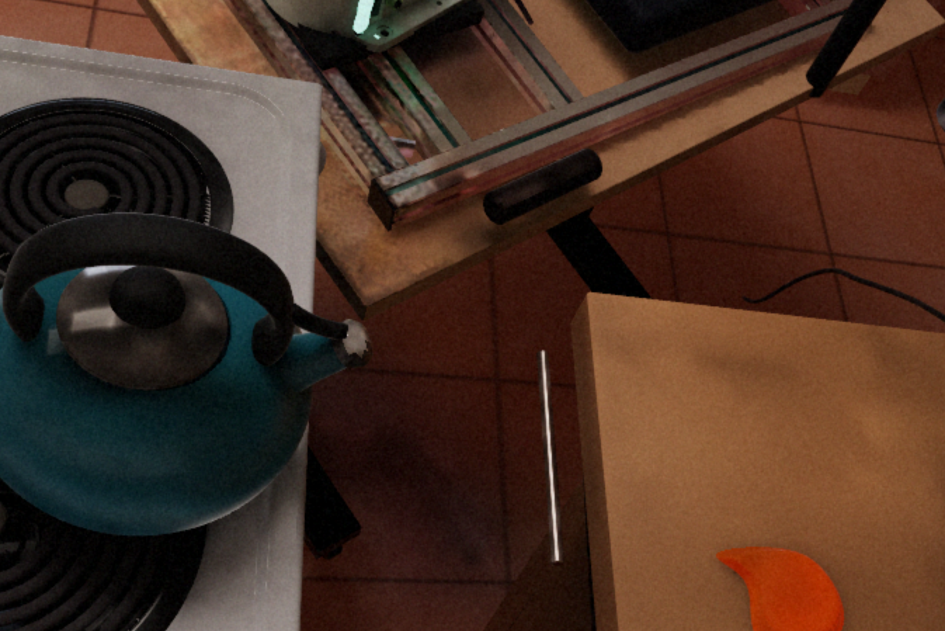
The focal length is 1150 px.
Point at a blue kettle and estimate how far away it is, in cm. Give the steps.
Pixel: (115, 432)
Opposite edges: (5, 275), (279, 474)
Size in pixels = √((279 − 5)² + (474 − 275)²) = 339 px
Real size ≈ 19.4 cm
Distance from the camera = focal length × real size / size in pixels = 1150 × 19.4 / 339 = 65.8 cm
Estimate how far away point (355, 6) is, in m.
1.116
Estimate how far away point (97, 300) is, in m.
0.662
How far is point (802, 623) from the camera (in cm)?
82.7
